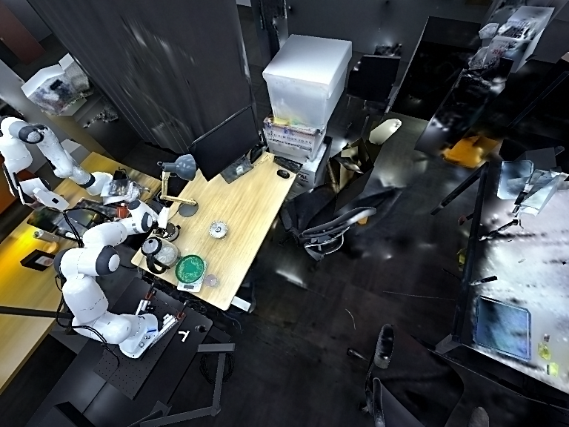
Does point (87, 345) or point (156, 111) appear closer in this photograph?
point (87, 345)

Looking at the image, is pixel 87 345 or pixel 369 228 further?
pixel 369 228

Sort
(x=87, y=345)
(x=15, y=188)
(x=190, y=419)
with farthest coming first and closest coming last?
1. (x=190, y=419)
2. (x=15, y=188)
3. (x=87, y=345)

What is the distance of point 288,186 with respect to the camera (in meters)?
1.811

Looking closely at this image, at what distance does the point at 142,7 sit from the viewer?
145.1 centimetres

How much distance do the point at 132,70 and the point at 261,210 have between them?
5.403ft

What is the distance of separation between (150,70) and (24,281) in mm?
1799

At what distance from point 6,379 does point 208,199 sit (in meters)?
1.567

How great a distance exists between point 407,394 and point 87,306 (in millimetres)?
1730

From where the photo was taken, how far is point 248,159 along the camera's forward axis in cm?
193.5

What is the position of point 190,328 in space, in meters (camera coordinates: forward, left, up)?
(1.395, 0.551, -0.677)

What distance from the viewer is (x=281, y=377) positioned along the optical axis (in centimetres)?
193.0

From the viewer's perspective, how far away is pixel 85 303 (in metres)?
0.902

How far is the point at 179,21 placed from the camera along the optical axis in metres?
1.428

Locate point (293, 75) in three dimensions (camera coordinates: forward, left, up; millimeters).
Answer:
(1488, -58, 866)

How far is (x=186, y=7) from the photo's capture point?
1.331 meters

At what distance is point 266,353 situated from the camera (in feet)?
6.598

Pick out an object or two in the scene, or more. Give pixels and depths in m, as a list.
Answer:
- carton (301, 144): 1.945 m
- office chair (414, 394): 1.413 m
- desk lamp (184, 171): 1.349 m
- black computer monitor (216, 142): 1.534 m
- white tub (301, 60): 1.553 m
